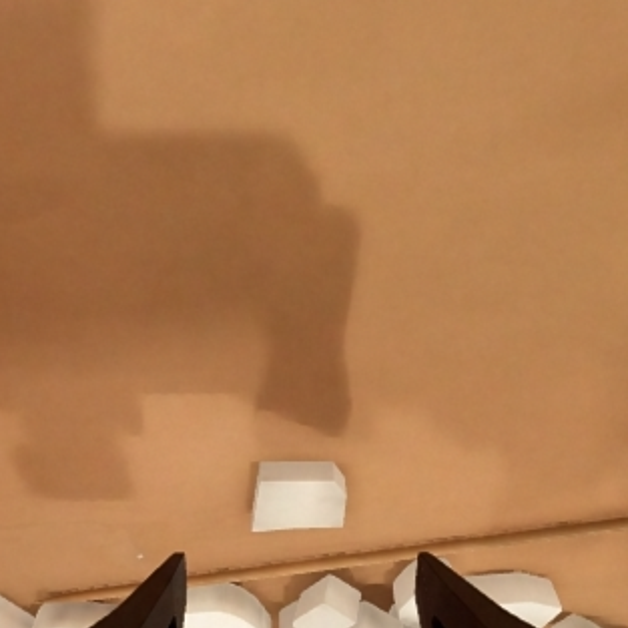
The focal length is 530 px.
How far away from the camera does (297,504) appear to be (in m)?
0.174

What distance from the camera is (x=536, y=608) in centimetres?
21.1

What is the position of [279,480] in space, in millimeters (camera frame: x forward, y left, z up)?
(167, 12, -58)

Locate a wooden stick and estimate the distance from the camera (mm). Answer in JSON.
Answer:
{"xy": [614, 526], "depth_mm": 196}

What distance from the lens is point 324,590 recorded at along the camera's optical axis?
0.668ft

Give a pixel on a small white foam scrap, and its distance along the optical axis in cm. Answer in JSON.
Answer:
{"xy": [295, 496], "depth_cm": 17.2}

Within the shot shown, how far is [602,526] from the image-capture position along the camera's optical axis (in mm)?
197

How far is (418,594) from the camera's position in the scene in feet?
0.434

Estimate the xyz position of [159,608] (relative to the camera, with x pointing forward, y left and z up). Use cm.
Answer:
(10.1, 3.2, -6.2)

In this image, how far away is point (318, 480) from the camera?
168 millimetres

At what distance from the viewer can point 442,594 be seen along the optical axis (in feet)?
0.374

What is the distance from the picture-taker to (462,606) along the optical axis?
104 millimetres
